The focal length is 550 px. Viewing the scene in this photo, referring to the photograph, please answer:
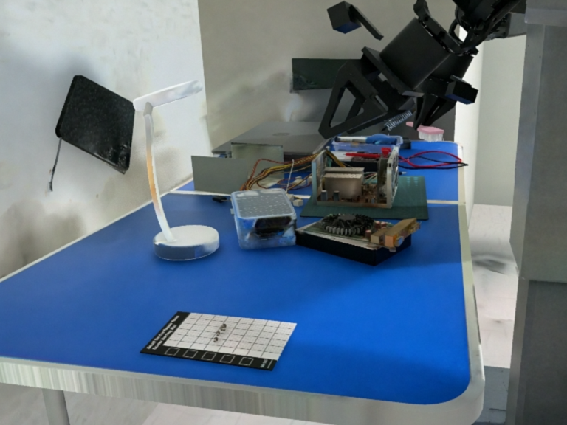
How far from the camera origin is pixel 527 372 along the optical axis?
2.938 ft

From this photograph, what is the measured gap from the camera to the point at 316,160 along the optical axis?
101.7 cm

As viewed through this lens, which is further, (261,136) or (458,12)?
(261,136)

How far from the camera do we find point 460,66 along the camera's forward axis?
0.935m

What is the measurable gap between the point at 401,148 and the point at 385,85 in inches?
31.65

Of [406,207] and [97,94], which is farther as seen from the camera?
[97,94]

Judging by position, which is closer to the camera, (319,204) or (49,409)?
(49,409)

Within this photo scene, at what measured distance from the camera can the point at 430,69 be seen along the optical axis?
0.597 metres

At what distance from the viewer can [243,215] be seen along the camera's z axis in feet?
2.668

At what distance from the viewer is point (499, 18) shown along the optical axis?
1.841 ft

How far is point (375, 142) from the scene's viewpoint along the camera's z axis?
4.323 ft

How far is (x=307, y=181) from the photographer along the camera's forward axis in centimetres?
116.5

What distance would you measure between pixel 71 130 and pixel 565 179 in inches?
35.62

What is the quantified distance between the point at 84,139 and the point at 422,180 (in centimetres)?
71.6

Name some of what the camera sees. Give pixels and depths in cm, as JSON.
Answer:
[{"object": "white desk lamp", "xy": [166, 247], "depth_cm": 78.0}, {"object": "clear screwdriver bit case", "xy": [267, 221], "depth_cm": 80.2}, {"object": "pink plastic brush", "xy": [432, 133], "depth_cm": 93.1}]

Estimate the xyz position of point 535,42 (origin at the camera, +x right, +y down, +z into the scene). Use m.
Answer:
(0.362, -0.244, 0.786)

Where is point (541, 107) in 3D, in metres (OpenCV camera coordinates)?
(0.350, -0.143, 0.743)

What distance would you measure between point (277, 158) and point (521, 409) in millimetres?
673
